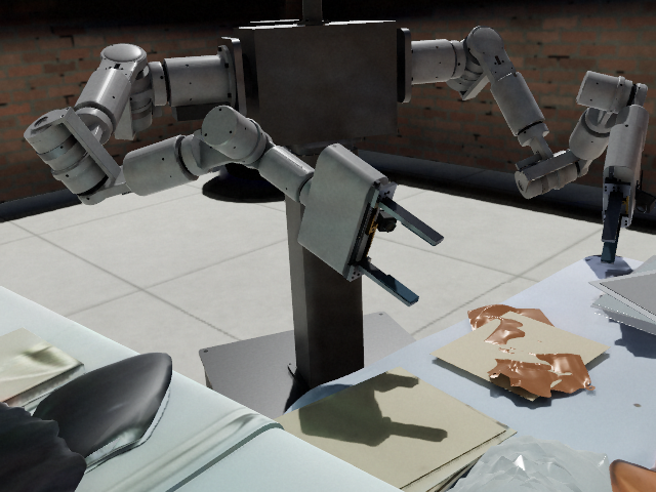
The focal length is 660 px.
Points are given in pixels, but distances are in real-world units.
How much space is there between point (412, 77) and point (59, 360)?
40.96 inches

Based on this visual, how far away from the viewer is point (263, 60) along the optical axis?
1289 mm

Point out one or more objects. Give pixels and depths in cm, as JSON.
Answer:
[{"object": "crumpled copper-brown sheet", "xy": [532, 376], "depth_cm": 84.9}, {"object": "beige sheet", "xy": [470, 354], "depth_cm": 92.2}]

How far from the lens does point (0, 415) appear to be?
52.1 cm

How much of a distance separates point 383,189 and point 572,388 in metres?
0.348

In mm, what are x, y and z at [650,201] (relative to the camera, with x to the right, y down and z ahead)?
(505, -70, 1038)

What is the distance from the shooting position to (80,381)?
58.5cm

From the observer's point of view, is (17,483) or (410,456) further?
(410,456)

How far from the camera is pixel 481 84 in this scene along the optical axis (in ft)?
5.074

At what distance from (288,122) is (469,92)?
0.487 m

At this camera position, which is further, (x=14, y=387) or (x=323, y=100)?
(x=323, y=100)

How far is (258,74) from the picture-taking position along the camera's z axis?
1.293 meters

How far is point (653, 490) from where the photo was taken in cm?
63.2

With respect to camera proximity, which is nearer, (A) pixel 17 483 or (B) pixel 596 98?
(A) pixel 17 483

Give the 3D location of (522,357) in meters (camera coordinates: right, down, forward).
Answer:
(0.266, 0.153, 0.909)

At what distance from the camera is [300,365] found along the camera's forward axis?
165.4cm

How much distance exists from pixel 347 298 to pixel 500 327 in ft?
1.942

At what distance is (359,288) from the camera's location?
1544 millimetres
